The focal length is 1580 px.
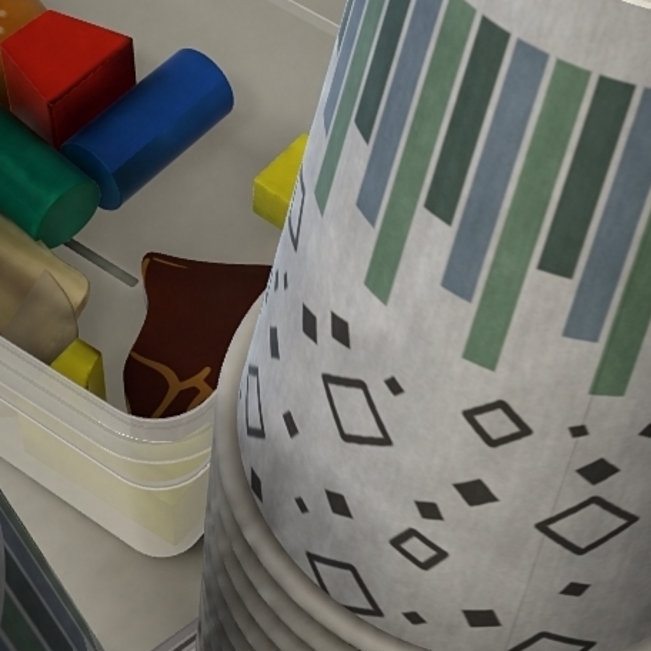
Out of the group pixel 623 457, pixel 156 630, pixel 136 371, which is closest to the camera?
pixel 623 457

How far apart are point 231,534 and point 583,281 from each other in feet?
0.31

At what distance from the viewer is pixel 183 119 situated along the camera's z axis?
0.55 meters

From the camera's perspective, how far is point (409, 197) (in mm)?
173

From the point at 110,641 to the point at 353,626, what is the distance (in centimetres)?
25.3

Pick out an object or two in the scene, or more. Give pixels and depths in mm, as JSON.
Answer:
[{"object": "blue cylinder", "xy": [127, 146], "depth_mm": 535}, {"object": "green cylinder", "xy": [14, 159], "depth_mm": 527}]

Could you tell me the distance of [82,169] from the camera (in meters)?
0.54

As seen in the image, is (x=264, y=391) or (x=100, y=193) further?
(x=100, y=193)

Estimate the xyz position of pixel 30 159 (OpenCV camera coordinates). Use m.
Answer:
(-0.099, -0.056, 0.527)

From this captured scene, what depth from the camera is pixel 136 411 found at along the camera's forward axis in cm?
49.0

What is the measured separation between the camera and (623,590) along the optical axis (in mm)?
214

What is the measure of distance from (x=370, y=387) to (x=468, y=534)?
25 mm

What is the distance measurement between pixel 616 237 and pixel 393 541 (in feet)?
0.21

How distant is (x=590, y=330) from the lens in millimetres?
172

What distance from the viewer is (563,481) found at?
7.58 inches

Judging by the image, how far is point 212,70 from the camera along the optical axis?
55.7cm

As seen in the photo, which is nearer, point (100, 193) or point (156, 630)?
point (156, 630)

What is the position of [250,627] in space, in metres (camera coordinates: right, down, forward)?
(-0.012, 0.049, 0.256)
